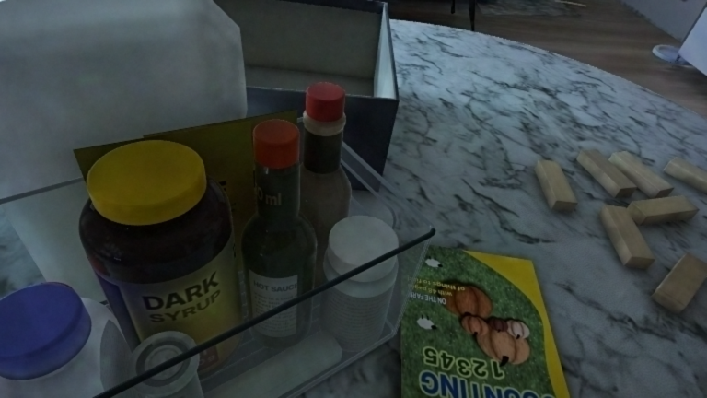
Looking through the camera, the green sauce bottle near (269,238) is about 261 millimetres away.
In the comparison between the surface at (159,34) and the surface at (665,211), the closer to the camera is the surface at (159,34).
The image puts the surface at (319,92) at a depth of 268 millimetres.
